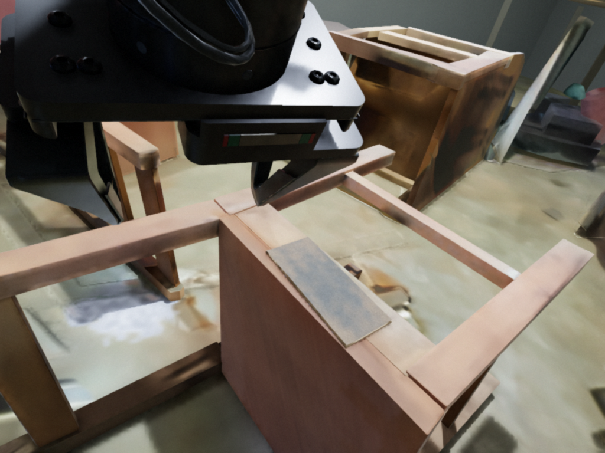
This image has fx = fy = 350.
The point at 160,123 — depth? 116.6 centimeters
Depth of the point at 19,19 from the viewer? 9.5 centimeters
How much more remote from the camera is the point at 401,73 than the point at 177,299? 45.2 centimeters
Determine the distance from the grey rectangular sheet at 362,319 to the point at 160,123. 105.7 centimeters
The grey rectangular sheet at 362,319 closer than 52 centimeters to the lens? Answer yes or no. yes
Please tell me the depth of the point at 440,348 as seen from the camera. 34.7 centimeters
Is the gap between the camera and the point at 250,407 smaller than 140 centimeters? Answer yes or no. yes
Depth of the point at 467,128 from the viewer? 118.9 centimeters
